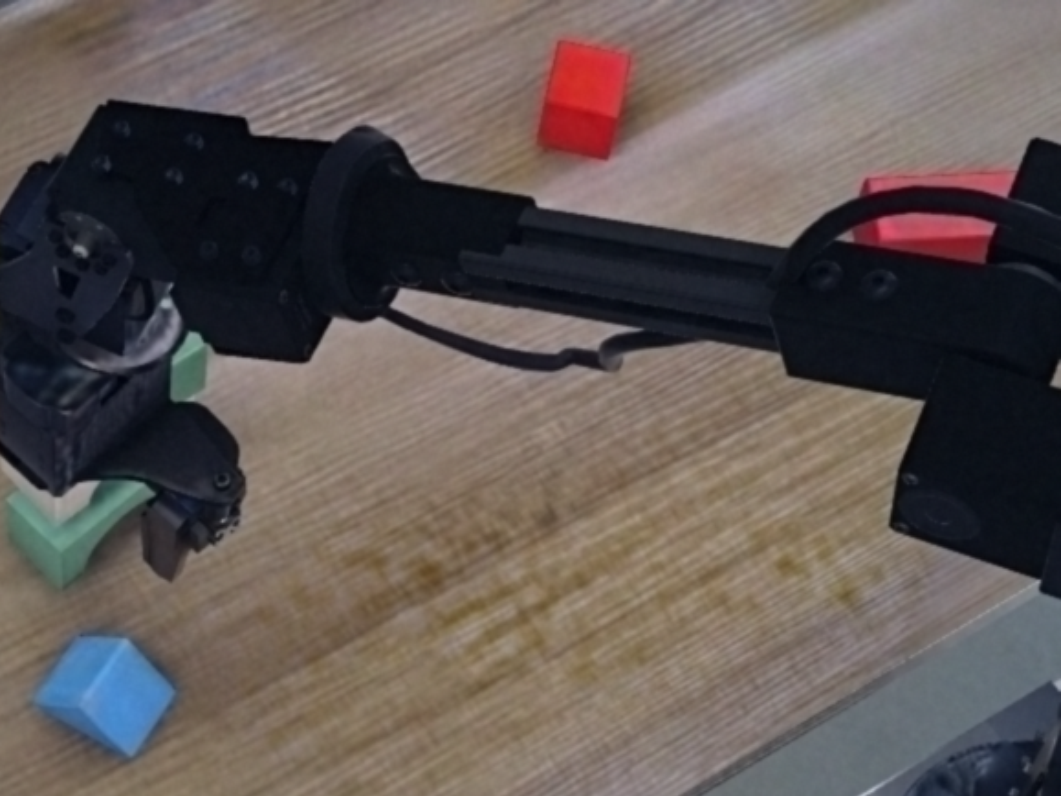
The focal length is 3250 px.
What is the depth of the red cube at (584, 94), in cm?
123.4
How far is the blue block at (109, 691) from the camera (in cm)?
115.9
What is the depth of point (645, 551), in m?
1.170
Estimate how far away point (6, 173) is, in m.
1.221
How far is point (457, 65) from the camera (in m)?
1.265
